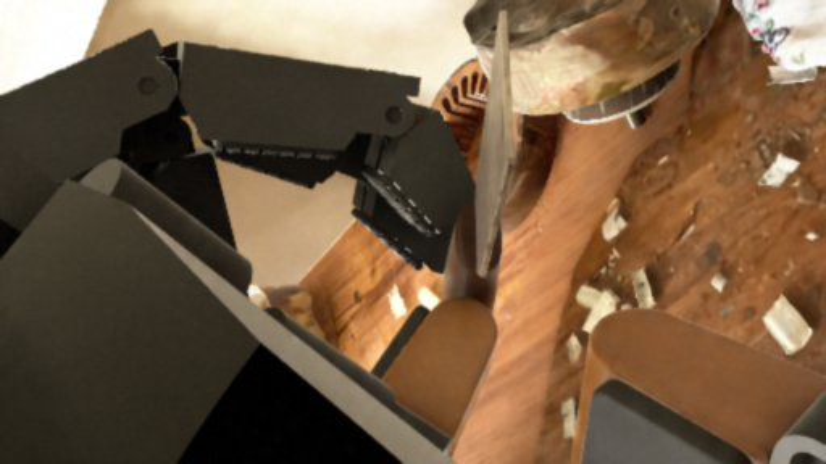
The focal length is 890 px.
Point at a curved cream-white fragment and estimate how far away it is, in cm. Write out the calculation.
Pixel: (783, 310)
Edges: (772, 306), (803, 346)
Apparent span = √((803 - 772)² + (346 - 306)²) = 51 px
Physical span ≈ 1.8 cm
Distance = focal length × physical span / apparent span = 890 × 1.8 / 51 = 31.4 cm
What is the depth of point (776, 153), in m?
0.321
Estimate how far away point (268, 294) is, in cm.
58.2
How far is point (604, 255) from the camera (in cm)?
38.8
